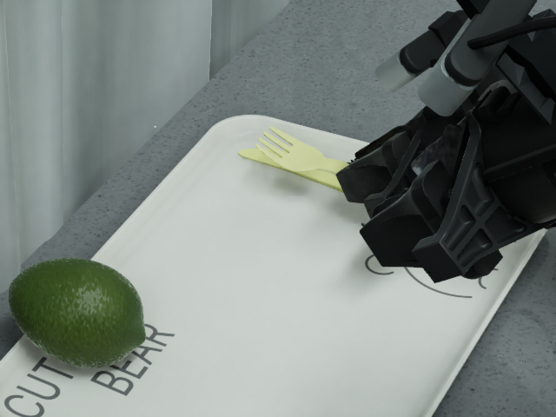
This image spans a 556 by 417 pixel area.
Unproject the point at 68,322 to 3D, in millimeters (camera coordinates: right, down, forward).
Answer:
(-128, 70, 1319)

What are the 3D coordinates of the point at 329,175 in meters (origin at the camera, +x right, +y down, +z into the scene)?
(0.036, -0.024, 1.523)

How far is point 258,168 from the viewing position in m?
1.535

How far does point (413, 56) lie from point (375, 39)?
355 mm

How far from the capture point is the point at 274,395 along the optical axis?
1.338 m

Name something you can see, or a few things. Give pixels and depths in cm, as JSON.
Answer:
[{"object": "light yellow fork", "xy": [304, 161], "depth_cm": 148.6}, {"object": "dark green fruit", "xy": [102, 315], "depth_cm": 132.0}]

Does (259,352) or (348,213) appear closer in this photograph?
(259,352)

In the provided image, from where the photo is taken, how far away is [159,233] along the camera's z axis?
4.826 ft

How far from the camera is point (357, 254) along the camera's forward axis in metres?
1.455

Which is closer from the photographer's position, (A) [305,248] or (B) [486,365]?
(B) [486,365]

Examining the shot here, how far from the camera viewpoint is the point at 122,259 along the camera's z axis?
1.446 meters

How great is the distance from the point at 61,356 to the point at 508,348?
0.939 feet

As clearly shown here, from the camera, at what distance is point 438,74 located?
3.119ft

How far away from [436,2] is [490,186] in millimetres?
743

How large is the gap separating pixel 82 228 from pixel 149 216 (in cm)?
4.7

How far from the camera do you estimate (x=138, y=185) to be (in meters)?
1.521

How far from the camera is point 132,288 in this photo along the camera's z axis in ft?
4.405
